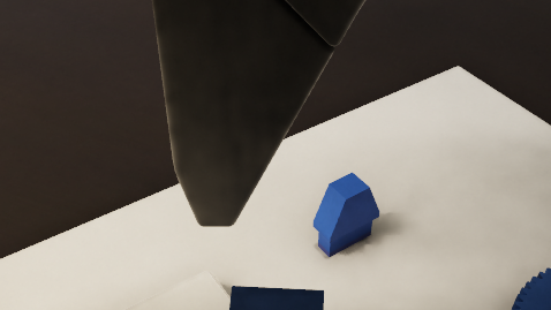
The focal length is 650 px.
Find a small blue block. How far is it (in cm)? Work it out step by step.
Location: (344, 219)
Edge pixels: (315, 228), (373, 196)
Span in the image = √((373 − 315)² + (228 − 196)²) = 66 px
True span ≈ 2.2 cm
Distance = focal length × true span / span in the image = 650 × 2.2 / 66 = 21.7 cm
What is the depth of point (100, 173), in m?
0.262
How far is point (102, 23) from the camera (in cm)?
34.3
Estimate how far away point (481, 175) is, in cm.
25.0
